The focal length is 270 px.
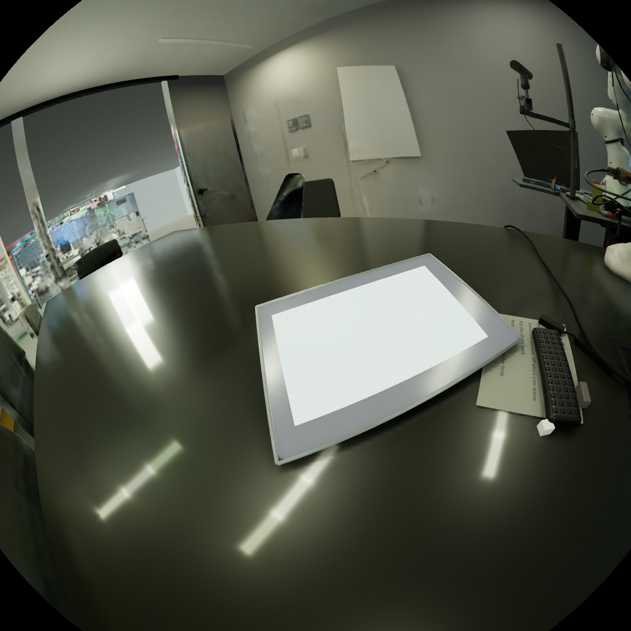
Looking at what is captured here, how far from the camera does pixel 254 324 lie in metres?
0.47

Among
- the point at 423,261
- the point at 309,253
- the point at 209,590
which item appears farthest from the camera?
the point at 309,253

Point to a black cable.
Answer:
(589,342)

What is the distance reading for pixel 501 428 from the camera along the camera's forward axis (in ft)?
0.69

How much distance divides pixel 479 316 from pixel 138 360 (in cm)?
58.1

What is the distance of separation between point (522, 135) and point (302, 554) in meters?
2.02

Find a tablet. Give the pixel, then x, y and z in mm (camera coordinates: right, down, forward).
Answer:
(321, 357), at (7, 49, 309)

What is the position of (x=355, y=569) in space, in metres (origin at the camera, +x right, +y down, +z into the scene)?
(0.030, 0.193, 0.140)

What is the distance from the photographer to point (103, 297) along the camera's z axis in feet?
2.89

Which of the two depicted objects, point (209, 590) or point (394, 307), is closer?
point (209, 590)

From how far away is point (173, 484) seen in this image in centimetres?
22.2

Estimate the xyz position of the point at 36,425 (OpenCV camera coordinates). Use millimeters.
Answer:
(-562, 222, 301)

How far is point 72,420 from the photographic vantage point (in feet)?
1.03

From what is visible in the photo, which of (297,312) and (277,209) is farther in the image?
(277,209)

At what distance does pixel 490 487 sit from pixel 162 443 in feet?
1.17

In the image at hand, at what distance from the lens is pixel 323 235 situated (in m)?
0.87

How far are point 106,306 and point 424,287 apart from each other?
3.258 feet

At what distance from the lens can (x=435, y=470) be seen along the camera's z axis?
0.20 metres

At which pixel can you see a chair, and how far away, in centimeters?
[293,209], 128.6 centimeters

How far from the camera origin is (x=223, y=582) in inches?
5.30
